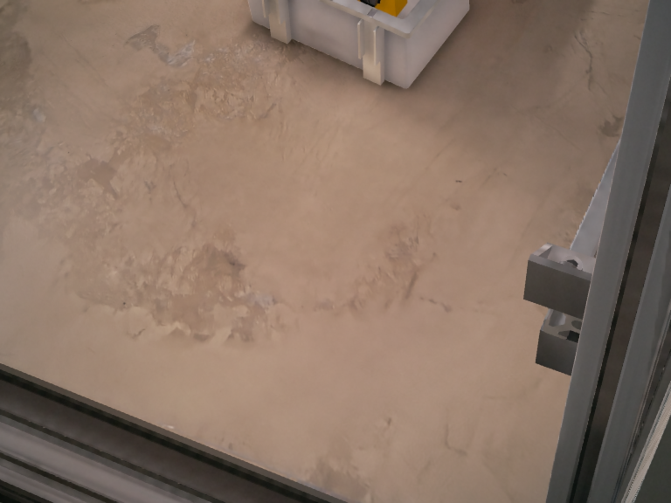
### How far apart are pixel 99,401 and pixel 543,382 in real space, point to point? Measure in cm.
The distance is about 30.7 centimetres.

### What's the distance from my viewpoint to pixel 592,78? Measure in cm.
I'd estimate 116.2 centimetres.

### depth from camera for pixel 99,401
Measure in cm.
It's roughly 101.3 centimetres from the lens.

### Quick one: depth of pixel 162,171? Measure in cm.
I'd say 112.5 centimetres.

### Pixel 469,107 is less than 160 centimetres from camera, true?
Yes

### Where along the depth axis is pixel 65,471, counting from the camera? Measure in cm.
Pixel 65,471 sits about 103.3 centimetres away.

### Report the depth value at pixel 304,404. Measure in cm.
Approximately 100.4 centimetres.

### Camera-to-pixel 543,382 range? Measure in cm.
Around 100.6 centimetres.

